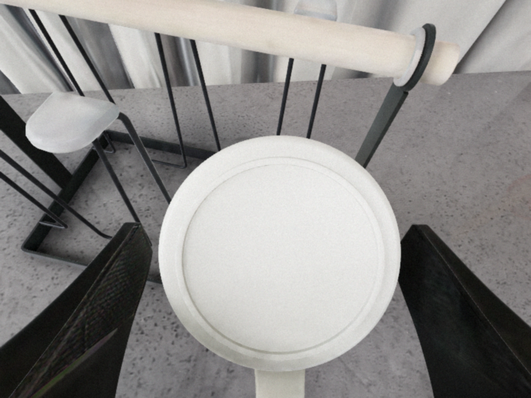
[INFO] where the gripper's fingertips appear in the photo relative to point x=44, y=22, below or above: Below
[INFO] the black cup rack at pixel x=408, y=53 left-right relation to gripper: Right
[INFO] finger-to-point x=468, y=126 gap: 35 cm
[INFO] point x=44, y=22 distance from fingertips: 31 cm
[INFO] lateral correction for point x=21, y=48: Left
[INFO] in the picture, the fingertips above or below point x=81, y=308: Above
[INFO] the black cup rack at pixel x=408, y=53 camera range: 9 cm
